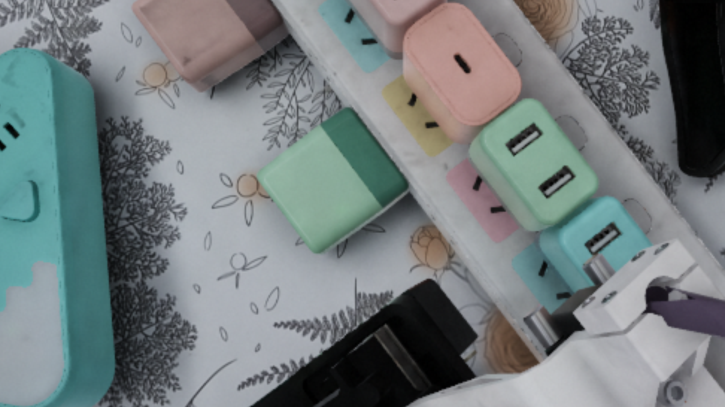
> How wide is the green plug located at x=354, y=169, so I know how far to open the claw? (in meters) A rough figure will do. Just the number.
0.05
> What's the depth of the salmon plug located at x=458, y=72 in this frame? (in meters) A rough figure will do. Just the number.
0.26
> From this vantage point, how far off is the pink plug located at x=188, y=23? (in meters) A rough figure will do. Just the number.
0.30
> How far from the camera would you say the green plug located at x=354, y=169 is? (in meters) A rough figure will do. Just the number.
0.30
> How distant is the salmon plug located at x=458, y=72 from the pink plug located at x=188, y=23? (in meters) A rough figure will do. Just the number.
0.12
